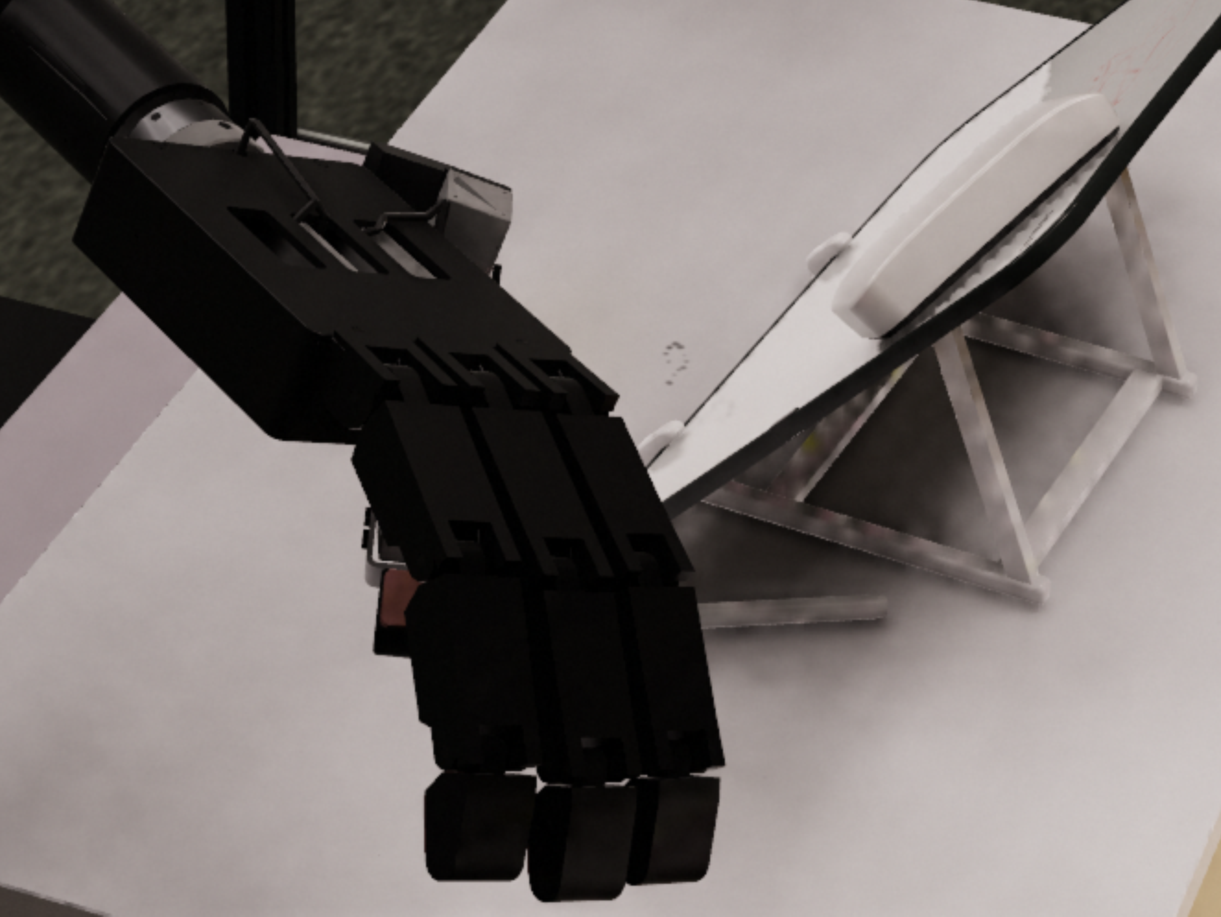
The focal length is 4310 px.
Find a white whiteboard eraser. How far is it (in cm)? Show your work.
Position in the image: (965, 196)
Edge pixels: (844, 324), (1100, 94)
Apparent size = sqrt((1100 - 844)**2 + (324 - 94)**2) = 344 px
True size ~ 12.7 cm
Depth = focal length * true size / apparent size = 4310 * 12.7 / 344 = 159.1 cm
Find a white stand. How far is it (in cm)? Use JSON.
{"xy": [1078, 473], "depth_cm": 182.0}
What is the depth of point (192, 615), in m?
1.743
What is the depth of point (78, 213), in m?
3.265
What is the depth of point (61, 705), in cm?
169.4
